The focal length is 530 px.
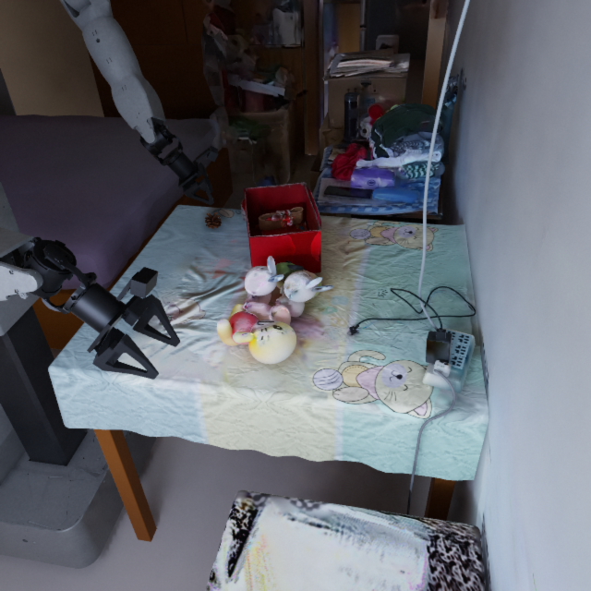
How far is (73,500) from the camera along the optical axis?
141.8 cm

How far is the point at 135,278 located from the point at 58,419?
2.981ft

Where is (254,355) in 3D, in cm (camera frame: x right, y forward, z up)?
(-8.3, 106.8, -12.2)

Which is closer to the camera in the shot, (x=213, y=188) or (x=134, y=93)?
(x=134, y=93)

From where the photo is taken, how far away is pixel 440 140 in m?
1.74

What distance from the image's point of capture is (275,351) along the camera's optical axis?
1.05m

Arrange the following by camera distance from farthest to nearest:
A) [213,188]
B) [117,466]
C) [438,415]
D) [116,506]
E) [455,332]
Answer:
[213,188]
[116,506]
[117,466]
[455,332]
[438,415]

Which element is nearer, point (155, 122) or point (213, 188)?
point (155, 122)

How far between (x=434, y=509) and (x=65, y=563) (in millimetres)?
1013

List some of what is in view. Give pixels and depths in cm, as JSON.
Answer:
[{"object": "black smartphone", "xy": [367, 195], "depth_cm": 170.6}, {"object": "white cloth", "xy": [415, 162], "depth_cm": 176.3}, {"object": "power strip", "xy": [437, 375], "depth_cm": 101.5}, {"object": "white cord", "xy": [424, 243], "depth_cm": 88.9}]

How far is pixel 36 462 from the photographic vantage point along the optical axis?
152.3cm

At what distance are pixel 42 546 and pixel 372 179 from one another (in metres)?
1.43

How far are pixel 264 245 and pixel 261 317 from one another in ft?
0.72

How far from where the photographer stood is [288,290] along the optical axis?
3.780 ft

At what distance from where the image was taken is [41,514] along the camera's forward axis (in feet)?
4.54

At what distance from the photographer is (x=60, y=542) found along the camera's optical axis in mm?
1376

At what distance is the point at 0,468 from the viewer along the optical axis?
1456mm

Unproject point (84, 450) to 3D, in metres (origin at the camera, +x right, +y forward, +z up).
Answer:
(-0.620, 1.551, -0.455)
